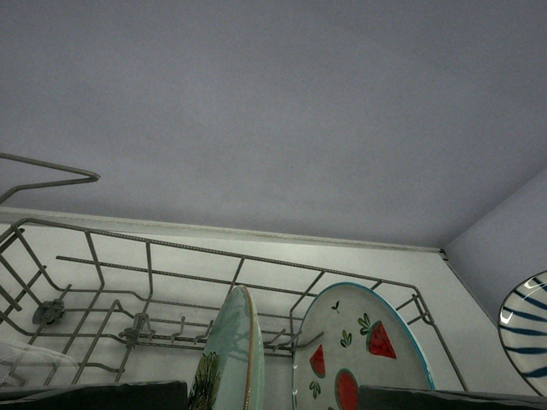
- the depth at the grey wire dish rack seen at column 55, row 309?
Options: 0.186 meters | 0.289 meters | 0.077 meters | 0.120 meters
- 0.289 meters
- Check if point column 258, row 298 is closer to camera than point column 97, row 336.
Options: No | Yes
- No
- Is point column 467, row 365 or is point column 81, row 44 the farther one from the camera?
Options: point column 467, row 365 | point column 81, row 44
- point column 467, row 365
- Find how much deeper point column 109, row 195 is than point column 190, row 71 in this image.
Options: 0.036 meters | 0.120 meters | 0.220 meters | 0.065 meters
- 0.120 meters
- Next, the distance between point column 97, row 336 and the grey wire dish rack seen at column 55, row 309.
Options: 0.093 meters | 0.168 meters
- 0.093 meters
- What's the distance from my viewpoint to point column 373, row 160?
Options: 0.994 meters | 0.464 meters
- 0.464 meters
